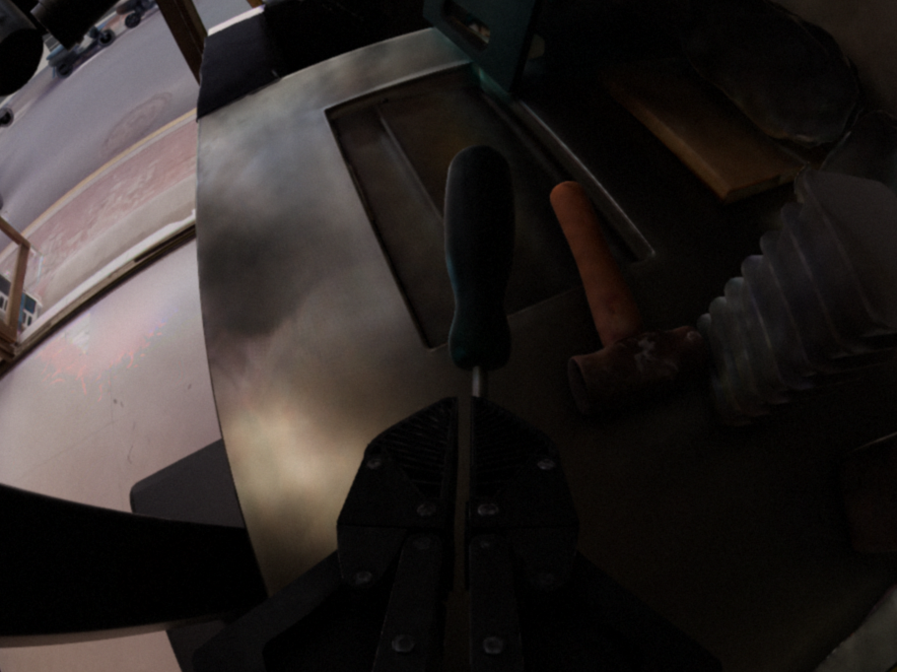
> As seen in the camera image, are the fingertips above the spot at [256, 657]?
Yes.
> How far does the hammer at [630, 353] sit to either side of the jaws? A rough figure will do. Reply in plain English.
The lateral move that lines the hand up with the hammer at [630, 353] is 0.08 m right.
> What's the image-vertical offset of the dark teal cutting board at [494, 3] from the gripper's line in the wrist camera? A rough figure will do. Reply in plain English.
Aligning the fingers with the dark teal cutting board at [494, 3], as seen in the wrist camera, takes a vertical move of 0.29 m up.
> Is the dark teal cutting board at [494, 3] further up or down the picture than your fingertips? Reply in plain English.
The dark teal cutting board at [494, 3] is further up in the picture.
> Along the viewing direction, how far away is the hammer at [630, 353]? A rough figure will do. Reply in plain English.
In this image, the depth of the hammer at [630, 353] is roughly 0.23 m.
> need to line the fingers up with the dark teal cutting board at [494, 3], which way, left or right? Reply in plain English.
To center on the dark teal cutting board at [494, 3], the arm must translate right.
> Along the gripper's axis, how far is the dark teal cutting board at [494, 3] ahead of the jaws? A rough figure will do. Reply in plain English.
The remaining forward travel before the fingers are even with the dark teal cutting board at [494, 3] is 0.27 m.
